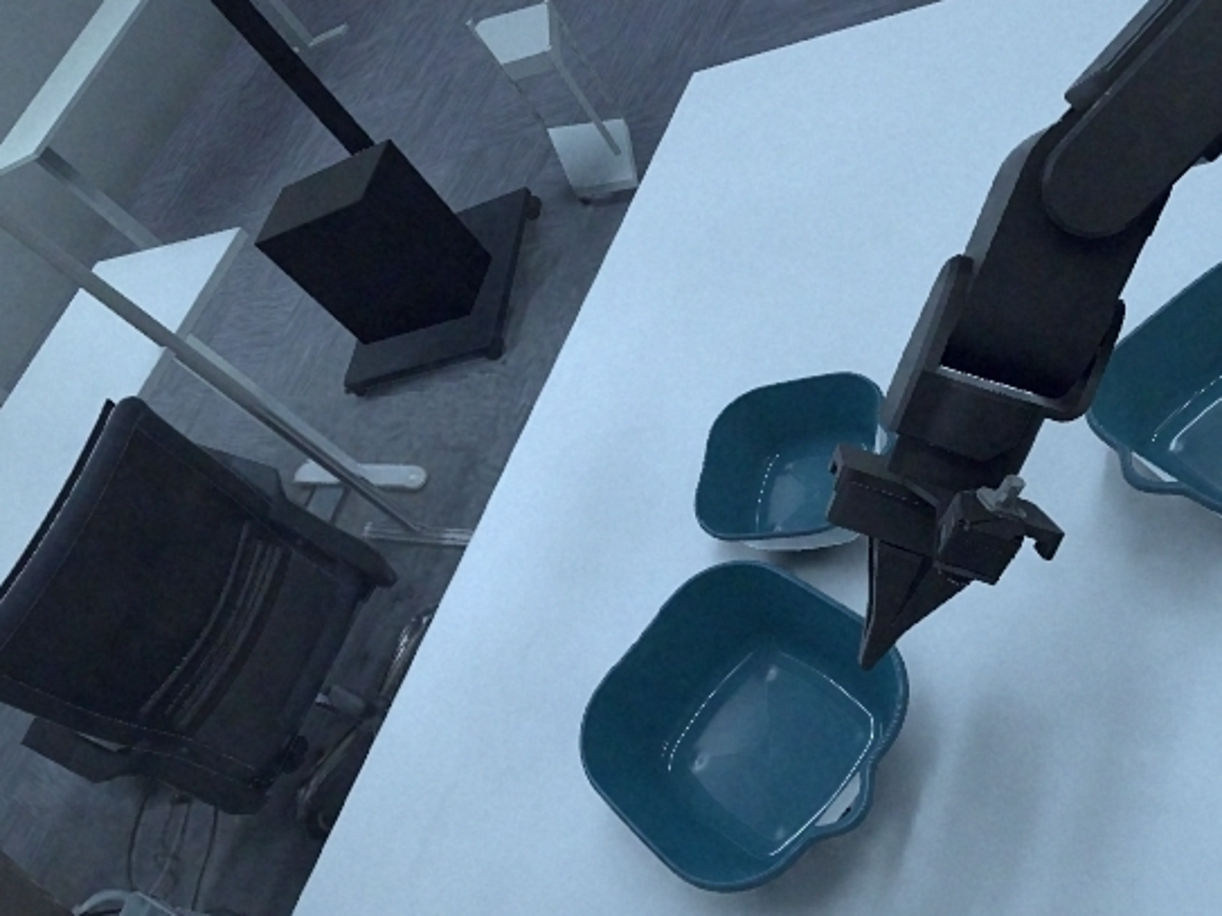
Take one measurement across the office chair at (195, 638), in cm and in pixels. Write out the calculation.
True size ≈ 53.6 cm
Opposite edges: (119, 778), (281, 481)
Apparent size = √((281 − 119)² + (778 − 481)²) = 338 px
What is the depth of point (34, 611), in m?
1.271
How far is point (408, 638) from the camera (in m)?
2.051
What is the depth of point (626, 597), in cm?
87.2
